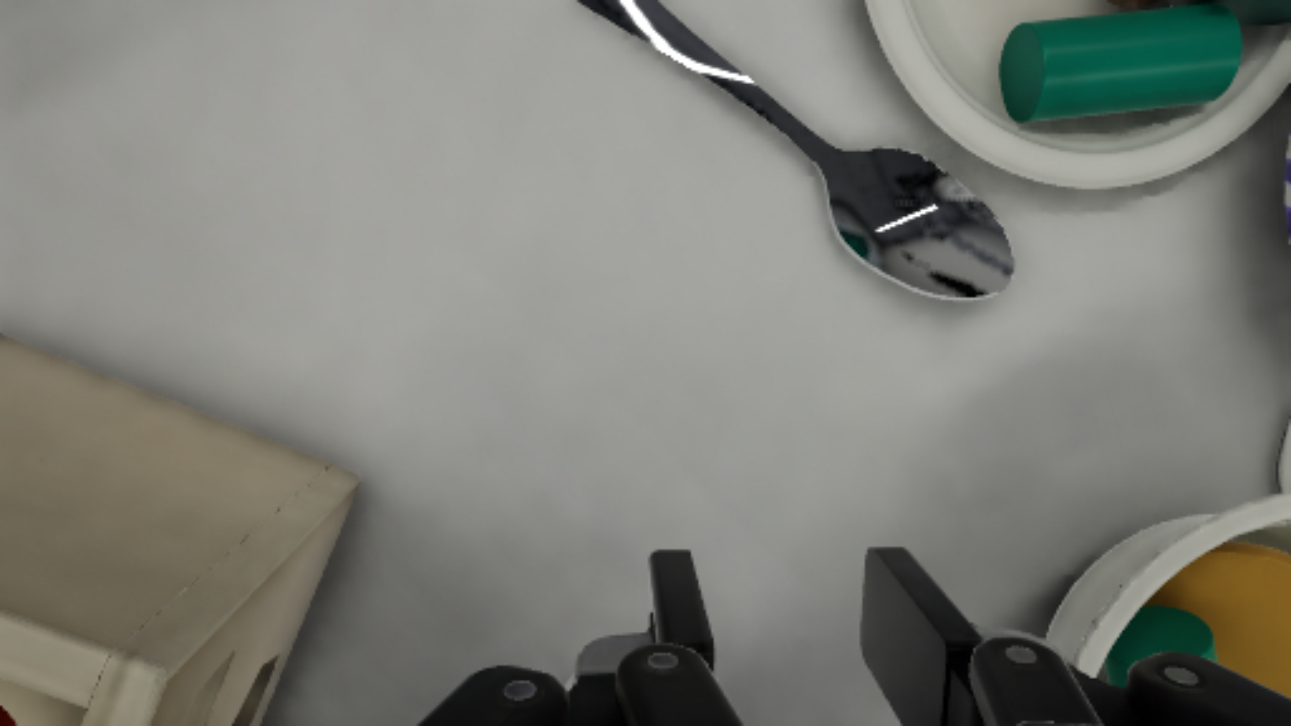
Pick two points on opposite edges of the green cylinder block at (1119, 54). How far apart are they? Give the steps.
Physical span ≈ 2.8 cm
Opposite edges: (1115, 12), (1126, 110)
Span in the image = √((1126 - 1115)² + (110 - 12)²) = 99 px
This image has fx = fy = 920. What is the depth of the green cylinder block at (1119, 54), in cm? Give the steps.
Distance = focal length × physical span / span in the image = 920 × 2.8 / 99 = 26.0 cm
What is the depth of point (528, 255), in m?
0.29
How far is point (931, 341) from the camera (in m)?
0.30
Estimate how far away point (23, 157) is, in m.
0.28
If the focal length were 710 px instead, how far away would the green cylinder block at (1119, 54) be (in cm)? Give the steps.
Distance = focal length × physical span / span in the image = 710 × 2.8 / 99 = 20.1 cm
